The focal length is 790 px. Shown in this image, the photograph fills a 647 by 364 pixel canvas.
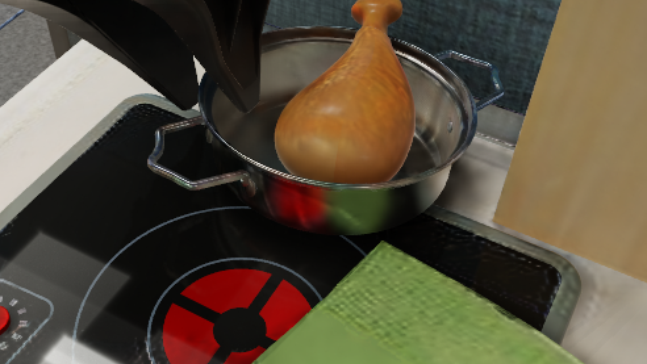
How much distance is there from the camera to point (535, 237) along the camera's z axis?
11.53 inches

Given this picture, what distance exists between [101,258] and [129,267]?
0.01 m

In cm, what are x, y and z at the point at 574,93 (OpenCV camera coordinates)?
(7.6, -2.7, 24.7)

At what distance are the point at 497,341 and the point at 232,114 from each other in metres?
0.14

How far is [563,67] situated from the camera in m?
0.24

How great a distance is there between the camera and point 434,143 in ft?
1.05

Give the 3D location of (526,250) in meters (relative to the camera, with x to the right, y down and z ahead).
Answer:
(0.072, 0.024, 0.284)

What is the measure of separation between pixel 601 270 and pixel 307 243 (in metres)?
0.10

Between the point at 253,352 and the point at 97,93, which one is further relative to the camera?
the point at 97,93

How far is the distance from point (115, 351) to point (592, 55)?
0.559 ft

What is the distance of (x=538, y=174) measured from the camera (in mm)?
273

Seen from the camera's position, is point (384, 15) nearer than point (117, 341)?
No

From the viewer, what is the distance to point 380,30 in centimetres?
30.6

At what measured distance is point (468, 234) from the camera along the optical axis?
0.944ft

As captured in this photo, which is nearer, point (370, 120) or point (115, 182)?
point (370, 120)

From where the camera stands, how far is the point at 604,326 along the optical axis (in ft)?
0.88

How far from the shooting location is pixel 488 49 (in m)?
0.40
